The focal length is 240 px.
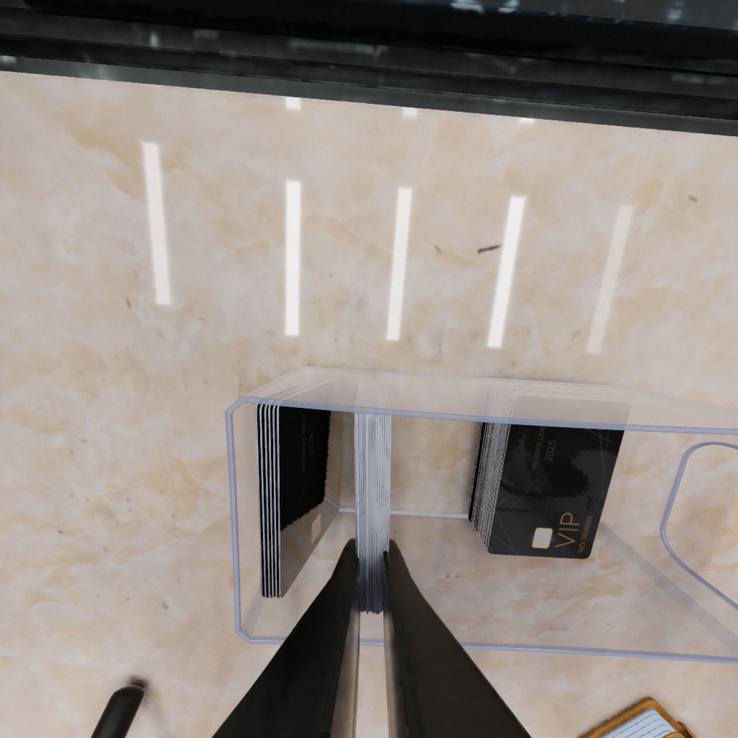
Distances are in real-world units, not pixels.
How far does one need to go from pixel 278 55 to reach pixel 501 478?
23.6 centimetres

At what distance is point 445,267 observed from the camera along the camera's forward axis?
0.13 meters

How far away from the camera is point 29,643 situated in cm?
17.2

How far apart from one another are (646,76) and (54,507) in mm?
413

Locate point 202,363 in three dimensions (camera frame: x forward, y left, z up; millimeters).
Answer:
(136, 93, 3)

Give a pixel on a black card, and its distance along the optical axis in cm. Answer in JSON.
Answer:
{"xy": [261, 529], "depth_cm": 9.3}

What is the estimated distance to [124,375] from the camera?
0.450ft

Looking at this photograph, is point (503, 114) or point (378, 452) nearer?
point (378, 452)

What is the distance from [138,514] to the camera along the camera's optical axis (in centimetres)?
15.3

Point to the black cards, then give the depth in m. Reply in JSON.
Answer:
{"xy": [483, 458], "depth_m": 0.134}

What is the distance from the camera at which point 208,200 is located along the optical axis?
12.1cm

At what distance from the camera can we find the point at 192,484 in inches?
5.89

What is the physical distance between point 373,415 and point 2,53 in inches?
10.63

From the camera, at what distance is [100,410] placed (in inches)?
5.54

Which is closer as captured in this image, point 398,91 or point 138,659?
point 398,91

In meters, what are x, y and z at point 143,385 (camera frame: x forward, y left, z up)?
(0.138, 0.129, -0.010)

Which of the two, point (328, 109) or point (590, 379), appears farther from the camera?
point (590, 379)

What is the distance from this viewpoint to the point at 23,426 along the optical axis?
0.14 meters

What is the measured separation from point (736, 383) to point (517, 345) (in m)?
0.13
